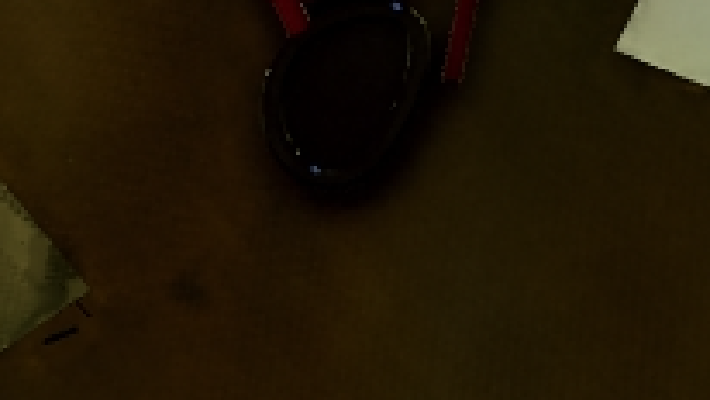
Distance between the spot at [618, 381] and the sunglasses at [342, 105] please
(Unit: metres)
0.12 m
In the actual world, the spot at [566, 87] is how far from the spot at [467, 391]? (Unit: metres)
0.10 m
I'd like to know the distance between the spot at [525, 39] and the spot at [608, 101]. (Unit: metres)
0.03 m
